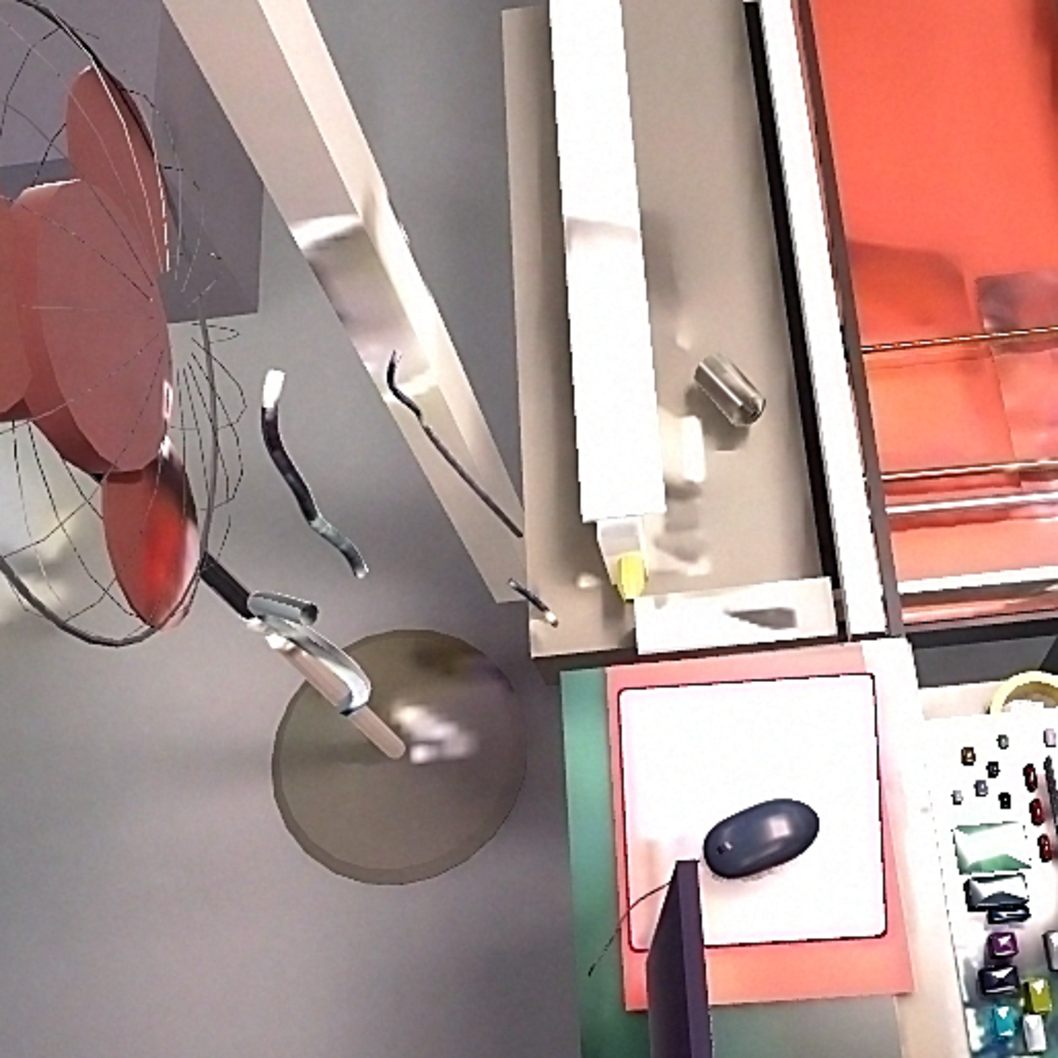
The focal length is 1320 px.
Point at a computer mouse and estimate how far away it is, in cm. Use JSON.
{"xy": [754, 834], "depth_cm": 123.5}
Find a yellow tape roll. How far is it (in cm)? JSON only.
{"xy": [1017, 684], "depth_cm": 138.2}
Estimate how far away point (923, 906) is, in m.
1.24
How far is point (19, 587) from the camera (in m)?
0.99
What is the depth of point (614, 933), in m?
1.25
